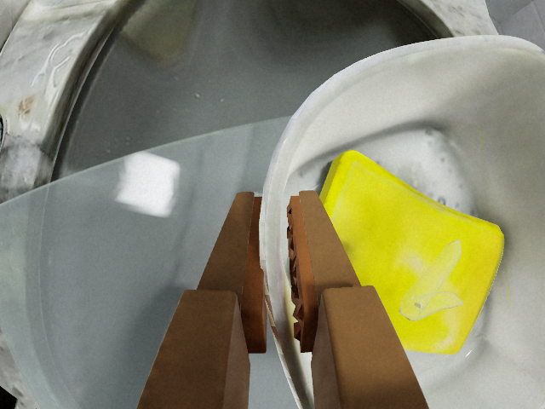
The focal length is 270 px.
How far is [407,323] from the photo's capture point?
0.343ft

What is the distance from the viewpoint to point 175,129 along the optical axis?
0.884ft

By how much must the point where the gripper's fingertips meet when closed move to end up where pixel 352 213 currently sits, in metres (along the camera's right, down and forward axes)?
(0.030, 0.001, 0.035)

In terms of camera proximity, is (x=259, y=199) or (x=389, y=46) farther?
(x=389, y=46)

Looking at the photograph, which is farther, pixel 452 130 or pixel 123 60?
pixel 123 60

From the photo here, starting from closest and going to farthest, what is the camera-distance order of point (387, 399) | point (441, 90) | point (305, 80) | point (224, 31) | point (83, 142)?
1. point (387, 399)
2. point (441, 90)
3. point (83, 142)
4. point (224, 31)
5. point (305, 80)

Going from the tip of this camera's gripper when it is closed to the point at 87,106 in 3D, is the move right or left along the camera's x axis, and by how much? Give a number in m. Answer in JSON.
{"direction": "left", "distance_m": 0.145}

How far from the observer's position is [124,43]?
0.572 feet

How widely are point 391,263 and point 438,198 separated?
5.6cm

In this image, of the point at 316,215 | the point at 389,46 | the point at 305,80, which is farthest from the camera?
the point at 305,80

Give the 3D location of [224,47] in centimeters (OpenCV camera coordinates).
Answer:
(-5.3, -17.5, 26.0)

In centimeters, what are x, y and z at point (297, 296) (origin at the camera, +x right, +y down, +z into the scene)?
(0.4, 1.4, 4.0)

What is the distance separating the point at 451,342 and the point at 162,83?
0.316 meters

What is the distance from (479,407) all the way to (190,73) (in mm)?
376

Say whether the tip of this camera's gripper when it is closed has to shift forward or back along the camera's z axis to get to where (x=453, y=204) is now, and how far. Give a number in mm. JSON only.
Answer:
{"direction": "forward", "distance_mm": 61}

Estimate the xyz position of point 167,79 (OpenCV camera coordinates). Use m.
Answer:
(-0.110, -0.130, 0.245)

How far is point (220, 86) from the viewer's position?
27.9 centimetres

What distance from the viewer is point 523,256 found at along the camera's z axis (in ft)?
0.323

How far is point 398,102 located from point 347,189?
0.127ft

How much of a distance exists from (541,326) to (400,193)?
0.123 metres

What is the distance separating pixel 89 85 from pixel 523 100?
0.264 meters

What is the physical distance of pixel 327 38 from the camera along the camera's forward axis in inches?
9.81

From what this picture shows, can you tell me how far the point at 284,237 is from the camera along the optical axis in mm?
121

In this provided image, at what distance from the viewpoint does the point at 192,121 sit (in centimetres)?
27.7

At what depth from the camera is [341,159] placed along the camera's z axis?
103 mm

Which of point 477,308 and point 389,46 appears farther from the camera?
point 389,46

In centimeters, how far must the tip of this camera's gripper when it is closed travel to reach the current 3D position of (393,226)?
6.2
